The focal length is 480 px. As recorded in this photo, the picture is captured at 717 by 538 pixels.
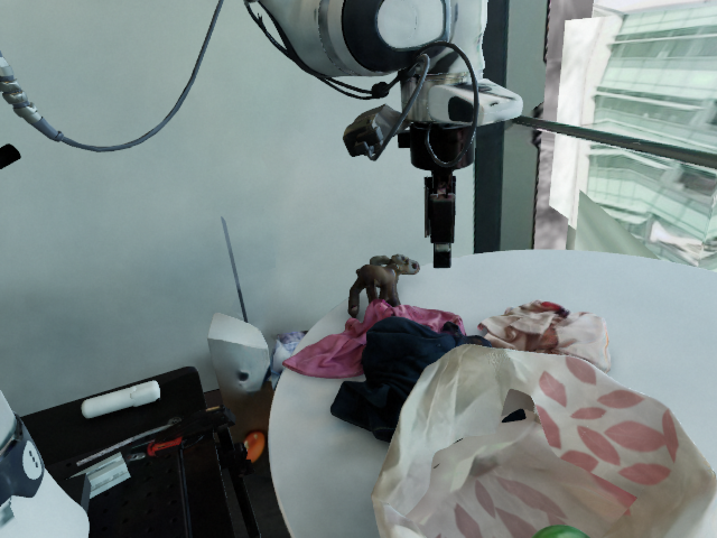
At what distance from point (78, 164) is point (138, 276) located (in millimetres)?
417

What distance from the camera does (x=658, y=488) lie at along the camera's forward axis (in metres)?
0.469

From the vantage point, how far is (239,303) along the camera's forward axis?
6.128 ft

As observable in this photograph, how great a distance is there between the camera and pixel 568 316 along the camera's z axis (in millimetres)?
804

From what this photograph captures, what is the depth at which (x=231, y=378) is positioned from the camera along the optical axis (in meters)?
1.411

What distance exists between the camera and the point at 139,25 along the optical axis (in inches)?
56.28

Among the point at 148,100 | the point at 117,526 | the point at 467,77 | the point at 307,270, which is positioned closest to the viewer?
the point at 467,77

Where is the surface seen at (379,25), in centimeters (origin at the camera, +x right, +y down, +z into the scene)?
(1.8, -21.2, 42.1)

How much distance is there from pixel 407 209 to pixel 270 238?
0.546 metres

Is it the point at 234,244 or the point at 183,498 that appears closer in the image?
the point at 183,498

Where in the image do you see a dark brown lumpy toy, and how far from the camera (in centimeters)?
(398, 266), 105.4 centimeters

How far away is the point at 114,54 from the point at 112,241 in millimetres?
594

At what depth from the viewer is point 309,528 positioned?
56.2 centimetres

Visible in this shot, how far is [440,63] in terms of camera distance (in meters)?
0.485

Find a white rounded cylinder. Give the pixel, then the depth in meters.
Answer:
[141, 398], 0.729 meters

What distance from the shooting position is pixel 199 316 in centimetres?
184.4

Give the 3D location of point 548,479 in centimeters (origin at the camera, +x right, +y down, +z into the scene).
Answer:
(23.2, 25.7, 59.2)

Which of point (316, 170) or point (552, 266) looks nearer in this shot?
point (552, 266)

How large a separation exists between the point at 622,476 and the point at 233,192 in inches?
58.10
